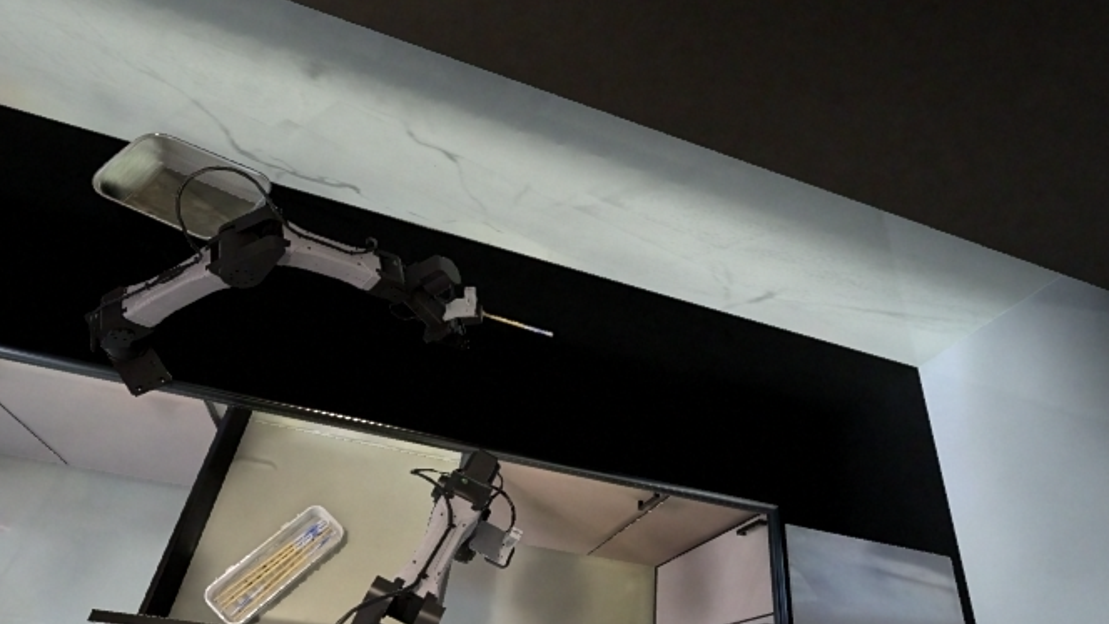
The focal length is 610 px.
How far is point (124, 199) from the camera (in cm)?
131.5
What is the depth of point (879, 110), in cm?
85.7
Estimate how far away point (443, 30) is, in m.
0.811
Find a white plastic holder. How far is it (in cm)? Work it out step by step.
Position in the image: (284, 534)
Edge pixels: (258, 545), (291, 585)
Span in pixels = sqrt((291 - 258)**2 + (585 - 545)**2) = 52 px
Actual span ~ 10.4 cm
Depth = focal length * actual span / span in pixels = 610 * 10.4 / 52 = 122.0 cm
